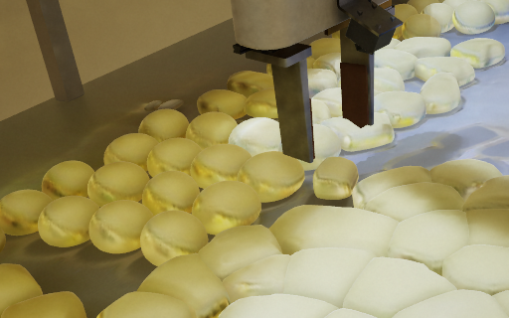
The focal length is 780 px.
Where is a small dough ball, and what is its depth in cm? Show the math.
Pixel: (114, 225)
Edge pixels: (107, 252), (129, 199)
Size in the image = sqrt((129 - 107)^2 + (252 - 199)^2) = 57 px
True size: about 4.2 cm
Distance = focal length * true size / size in the image = 780 * 4.2 / 57 = 57.5 cm
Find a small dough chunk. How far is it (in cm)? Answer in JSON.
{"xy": [341, 180], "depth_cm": 57.6}
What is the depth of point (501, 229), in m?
0.45
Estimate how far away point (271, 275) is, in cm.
45.3
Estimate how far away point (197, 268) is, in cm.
47.4
